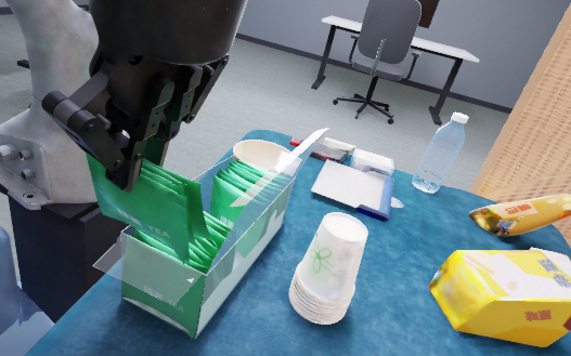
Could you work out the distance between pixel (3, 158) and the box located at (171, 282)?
34.4 centimetres
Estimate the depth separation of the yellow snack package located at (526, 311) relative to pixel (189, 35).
29.3 centimetres
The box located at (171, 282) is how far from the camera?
32.7 centimetres
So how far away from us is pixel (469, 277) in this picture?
49.4 centimetres
